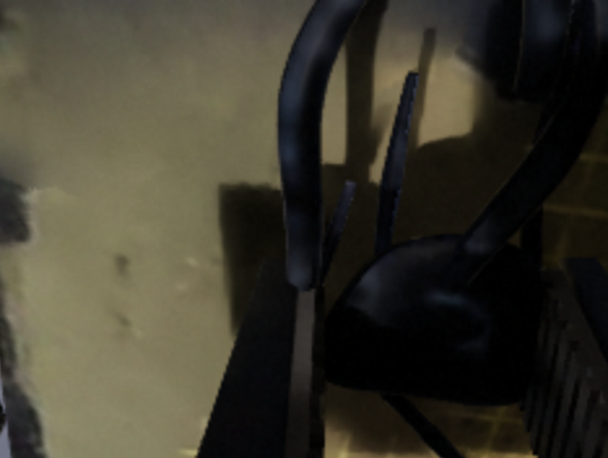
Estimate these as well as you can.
Taking 20 cm as the threshold, is the point at 533,206 beyond it from the camera? No
Taking 4.3 cm as the threshold, is the point at 383,357 beyond it from the camera? Yes
Taking 6 cm as the threshold, is the point at 422,386 beyond it from the camera? Yes
Taking 20 cm as the threshold, is the point at 427,243 beyond it from the camera? No
Taking 20 cm as the threshold, is the point at 341,363 beyond it from the camera? No
Taking 5 cm as the threshold, is the point at 271,347 beyond it from the camera? Yes
